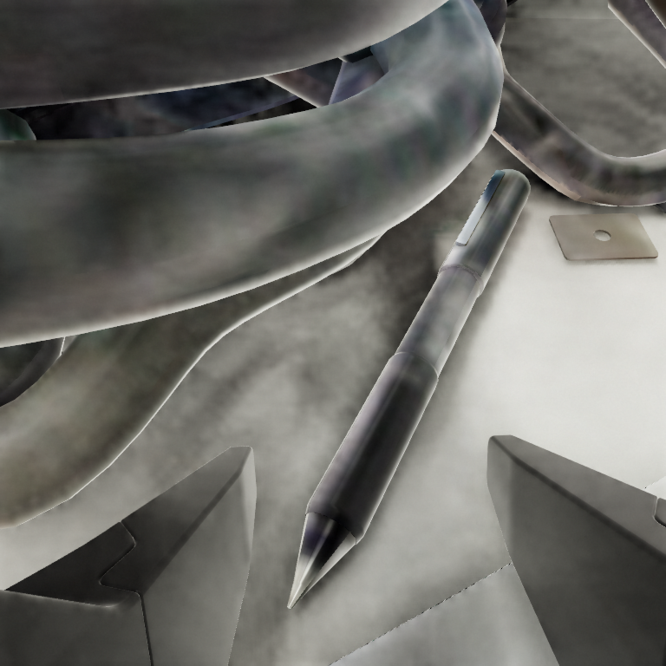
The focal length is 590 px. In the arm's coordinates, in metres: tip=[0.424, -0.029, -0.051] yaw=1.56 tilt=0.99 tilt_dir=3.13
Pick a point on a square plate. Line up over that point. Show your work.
Square plate: at (630, 243)
Where the gripper would land: (370, 480)
Gap right in the image ≈ 0.082 m
Gap up in the image ≈ 0.076 m
Image right, in the arm's axes = (cos(yaw), sin(yaw)) = (cos(1.56), sin(1.56)) = (0.011, 1.000)
Image up, in the arm's axes = (-sin(yaw), cos(yaw)) = (-1.000, 0.011)
Move = gap right × image right + gap up × image up = 0.082 × (0.011, 1.000) + 0.076 × (-1.000, 0.011) = (-0.075, 0.083) m
Goal = tip + move = (0.424, -0.029) + (-0.075, 0.083) = (0.349, 0.054) m
Length of the move = √((-0.075)² + 0.083²) = 0.112 m
Lined up before the move (within 0.02 m)? 0.112 ≥ 0.02, so no
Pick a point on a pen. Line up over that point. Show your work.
Pen: at (443, 320)
Where the gripper would land: (370, 480)
Gap right in the image ≈ 0.021 m
Gap up in the image ≈ 0.040 m
Image right, in the arm's axes = (cos(yaw), sin(yaw)) = (cos(1.56), sin(1.56)) = (0.011, 1.000)
Image up, in the arm's axes = (-sin(yaw), cos(yaw)) = (-1.000, 0.011)
Move = gap right × image right + gap up × image up = 0.021 × (0.011, 1.000) + 0.040 × (-1.000, 0.011) = (-0.040, 0.021) m
Goal = tip + move = (0.424, -0.029) + (-0.040, 0.021) = (0.384, -0.008) m
Length of the move = √((-0.040)² + 0.021²) = 0.045 m
Lined up before the move (within 0.02 m)? 0.045 ≥ 0.02, so no
